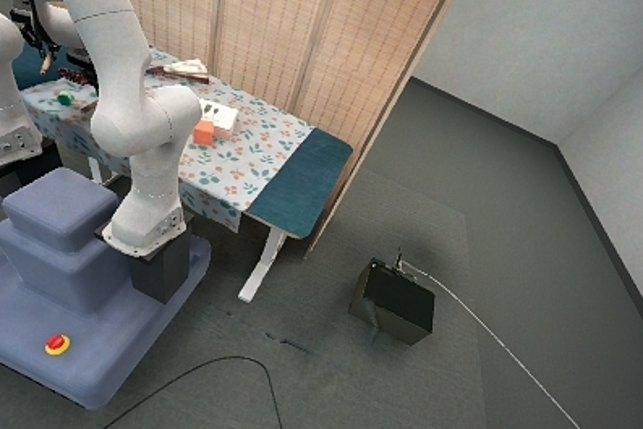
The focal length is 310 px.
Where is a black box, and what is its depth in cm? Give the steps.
Pixel: (389, 308)
Endpoints: (356, 282), (432, 322)
Span in pixels = √((432 - 356)² + (322 - 282)²) = 86 px
True span ≈ 46.9 cm
Depth = focal length · true span / span in pixels = 310 · 46.9 / 86 = 169.1 cm
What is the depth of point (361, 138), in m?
1.858
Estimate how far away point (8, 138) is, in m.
0.879
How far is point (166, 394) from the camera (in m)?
1.307
